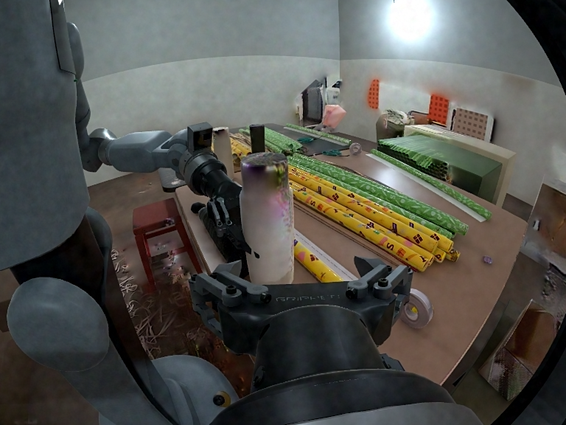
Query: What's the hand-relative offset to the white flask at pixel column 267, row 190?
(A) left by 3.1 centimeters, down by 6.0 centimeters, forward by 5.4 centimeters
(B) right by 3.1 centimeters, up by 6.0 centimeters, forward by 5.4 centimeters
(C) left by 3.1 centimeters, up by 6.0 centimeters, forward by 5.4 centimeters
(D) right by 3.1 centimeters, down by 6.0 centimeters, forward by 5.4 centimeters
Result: (C) left by 3.1 centimeters, up by 6.0 centimeters, forward by 5.4 centimeters
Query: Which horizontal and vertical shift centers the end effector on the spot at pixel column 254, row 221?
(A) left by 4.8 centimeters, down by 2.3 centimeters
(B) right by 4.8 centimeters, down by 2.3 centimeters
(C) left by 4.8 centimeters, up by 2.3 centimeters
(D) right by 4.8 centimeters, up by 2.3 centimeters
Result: (C) left by 4.8 centimeters, up by 2.3 centimeters
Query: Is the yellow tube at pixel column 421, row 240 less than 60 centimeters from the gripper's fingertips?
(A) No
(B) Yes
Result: (B) Yes
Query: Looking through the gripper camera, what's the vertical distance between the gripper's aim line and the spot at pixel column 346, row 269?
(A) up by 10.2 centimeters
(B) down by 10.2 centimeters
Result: (B) down by 10.2 centimeters
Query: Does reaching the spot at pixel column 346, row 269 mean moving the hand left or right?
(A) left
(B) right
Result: (B) right
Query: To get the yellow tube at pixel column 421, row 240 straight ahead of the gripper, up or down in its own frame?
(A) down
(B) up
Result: (A) down
